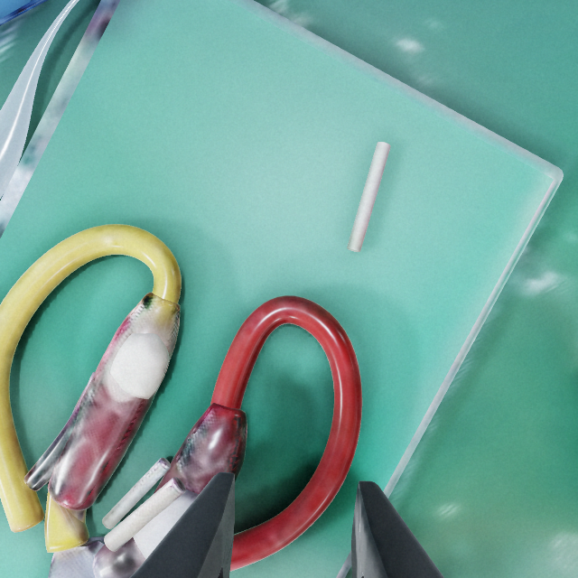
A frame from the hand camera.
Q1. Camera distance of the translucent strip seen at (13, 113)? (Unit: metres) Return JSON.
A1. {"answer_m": 0.20}

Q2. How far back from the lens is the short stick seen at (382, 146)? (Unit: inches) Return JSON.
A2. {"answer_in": 8}

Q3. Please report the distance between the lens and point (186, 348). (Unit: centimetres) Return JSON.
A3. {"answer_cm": 20}

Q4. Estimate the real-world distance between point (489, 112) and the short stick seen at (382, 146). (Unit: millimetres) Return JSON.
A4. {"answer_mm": 44}

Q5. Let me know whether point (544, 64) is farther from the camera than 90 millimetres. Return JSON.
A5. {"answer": true}

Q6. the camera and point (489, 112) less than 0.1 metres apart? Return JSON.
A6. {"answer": false}

